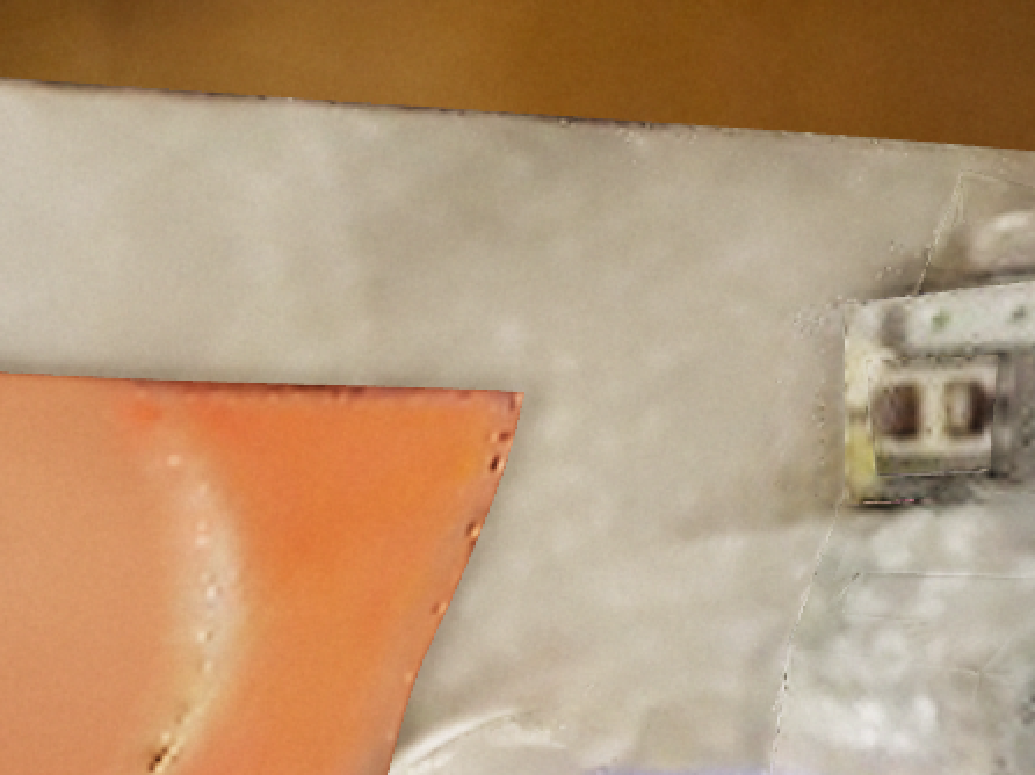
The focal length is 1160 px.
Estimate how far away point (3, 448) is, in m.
0.204
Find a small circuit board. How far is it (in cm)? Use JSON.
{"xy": [961, 386], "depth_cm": 22.5}
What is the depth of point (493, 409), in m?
0.223
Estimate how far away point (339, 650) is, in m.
0.219
